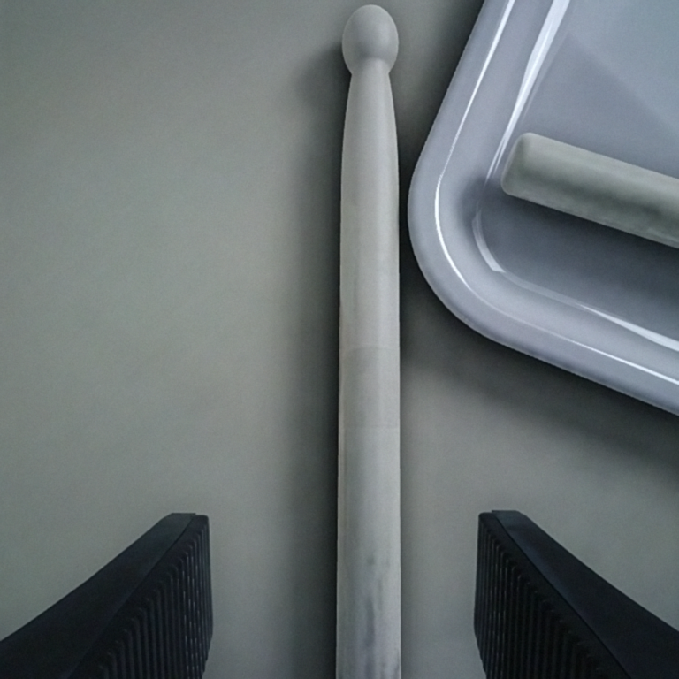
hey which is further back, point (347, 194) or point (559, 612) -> point (347, 194)
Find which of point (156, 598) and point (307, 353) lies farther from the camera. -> point (307, 353)
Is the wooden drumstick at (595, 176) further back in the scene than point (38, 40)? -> no
